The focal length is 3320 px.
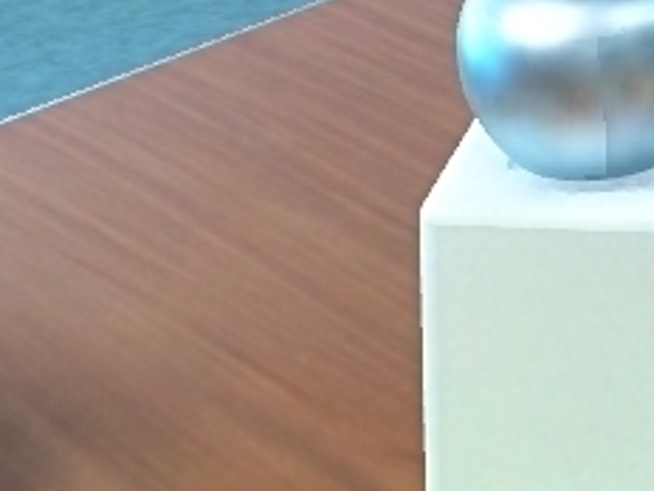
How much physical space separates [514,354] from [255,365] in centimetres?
9.4

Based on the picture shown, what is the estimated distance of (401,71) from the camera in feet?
1.58

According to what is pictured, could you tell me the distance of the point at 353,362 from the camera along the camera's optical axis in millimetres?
406

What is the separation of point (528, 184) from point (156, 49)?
6.456ft

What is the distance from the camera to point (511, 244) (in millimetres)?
314

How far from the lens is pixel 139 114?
0.48m

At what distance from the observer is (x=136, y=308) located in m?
0.43

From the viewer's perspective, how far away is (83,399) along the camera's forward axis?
0.41m

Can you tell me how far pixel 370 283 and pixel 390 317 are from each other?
0.033ft

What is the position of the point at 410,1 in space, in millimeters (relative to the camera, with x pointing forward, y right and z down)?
(506, 13, -37)

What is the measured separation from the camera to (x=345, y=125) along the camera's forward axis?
1.537ft

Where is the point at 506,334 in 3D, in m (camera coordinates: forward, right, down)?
(0.318, 0.017, 0.009)

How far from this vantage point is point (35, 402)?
407 mm

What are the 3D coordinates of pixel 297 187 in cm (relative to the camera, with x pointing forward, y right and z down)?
(45.2, -0.4, -0.8)

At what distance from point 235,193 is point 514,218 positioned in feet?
0.47

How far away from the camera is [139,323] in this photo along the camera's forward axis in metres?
0.42
